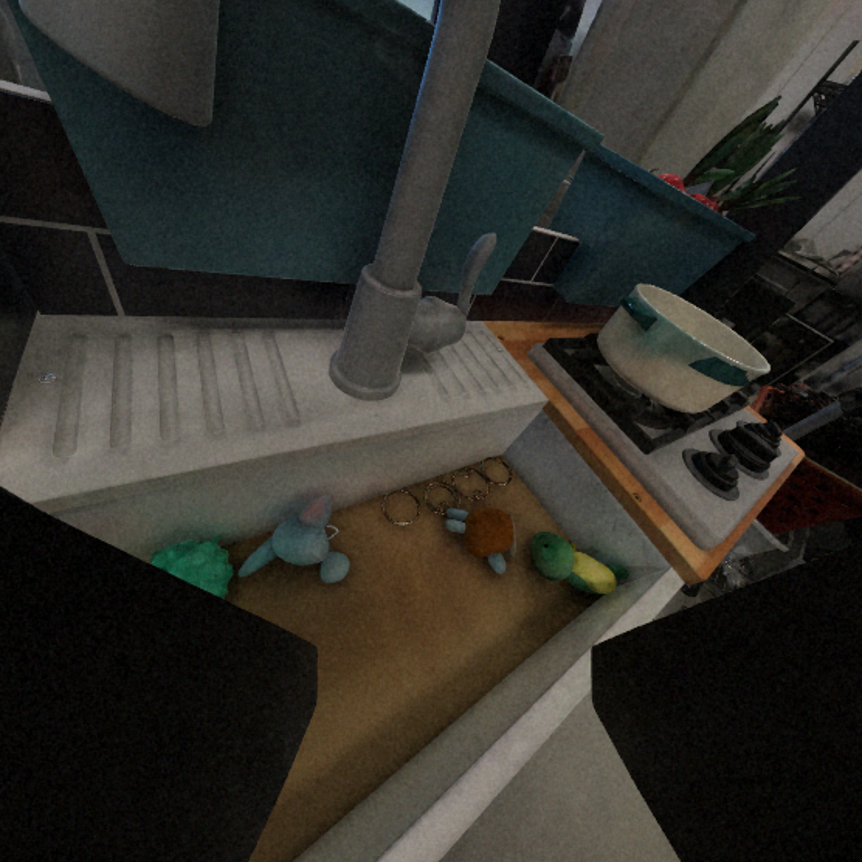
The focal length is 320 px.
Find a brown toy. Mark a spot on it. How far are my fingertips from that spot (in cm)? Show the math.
Where the fingertips would meet: pixel (454, 670), depth ≈ 6.4 cm
Brown toy: pixel (489, 521), depth ≈ 25.7 cm
Forward = object depth - fingertip depth = 25.7 - 6.4 = 19.3 cm
Right of the fingertips ≈ 3.9 cm
Down from the fingertips ≈ 4.0 cm
Straight-line distance = sqrt(forward^2 + right^2 + down^2) = sqrt(19.3^2 + 3.9^2 + 4.0^2) = 20.1 cm
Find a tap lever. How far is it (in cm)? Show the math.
Pixel: (489, 241)
Edge pixels: (458, 308), (488, 234)
Size in pixels = sqrt((488 - 458)^2 + (308 - 234)^2) = 80 px
Actual size ≈ 4.7 cm
Distance from the camera = focal length * actual size / size in pixels = 320 * 4.7 / 80 = 18.8 cm
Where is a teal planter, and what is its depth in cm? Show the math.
Pixel: (625, 236)
Edge pixels: (604, 305), (673, 186)
Size in pixels = sqrt((673 - 604)^2 + (305 - 186)^2) = 138 px
Actual size ≈ 13.3 cm
Distance from the camera = focal length * actual size / size in pixels = 320 * 13.3 / 138 = 30.8 cm
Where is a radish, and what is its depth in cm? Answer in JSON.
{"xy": [713, 154], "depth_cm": 28.5}
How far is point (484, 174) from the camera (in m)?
0.18
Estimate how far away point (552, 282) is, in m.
0.35
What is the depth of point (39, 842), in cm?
2.1
